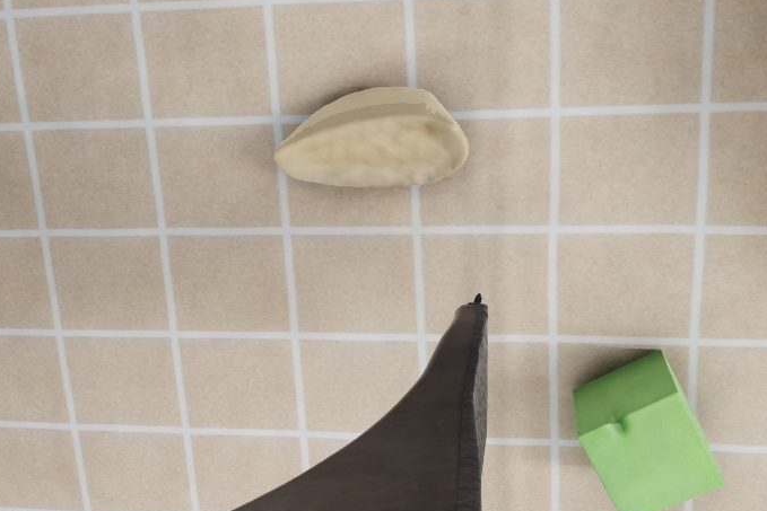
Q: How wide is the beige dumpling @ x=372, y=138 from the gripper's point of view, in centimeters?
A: roughly 3.2 cm
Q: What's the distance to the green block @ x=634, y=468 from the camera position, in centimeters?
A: roughly 19.5 cm
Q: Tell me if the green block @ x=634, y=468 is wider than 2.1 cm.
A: yes
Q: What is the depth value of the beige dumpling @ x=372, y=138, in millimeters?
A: roughly 192 mm
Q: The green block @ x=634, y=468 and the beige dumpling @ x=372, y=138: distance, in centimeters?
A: roughly 12.9 cm
